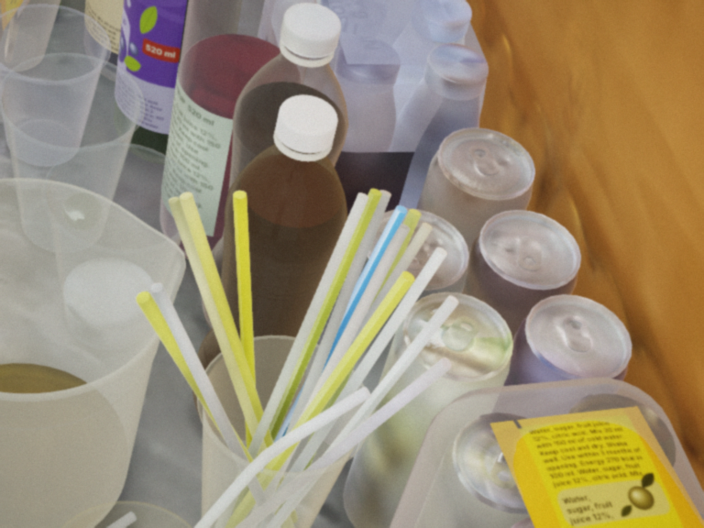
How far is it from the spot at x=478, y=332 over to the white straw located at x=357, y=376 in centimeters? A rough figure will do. around 6 cm
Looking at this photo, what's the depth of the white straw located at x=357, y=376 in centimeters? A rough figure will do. around 69 cm
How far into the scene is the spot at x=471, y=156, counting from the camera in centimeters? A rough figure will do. around 78 cm
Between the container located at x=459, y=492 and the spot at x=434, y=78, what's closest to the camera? the container located at x=459, y=492
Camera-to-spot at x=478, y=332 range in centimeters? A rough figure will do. around 69 cm
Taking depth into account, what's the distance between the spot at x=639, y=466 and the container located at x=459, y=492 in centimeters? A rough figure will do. around 9 cm
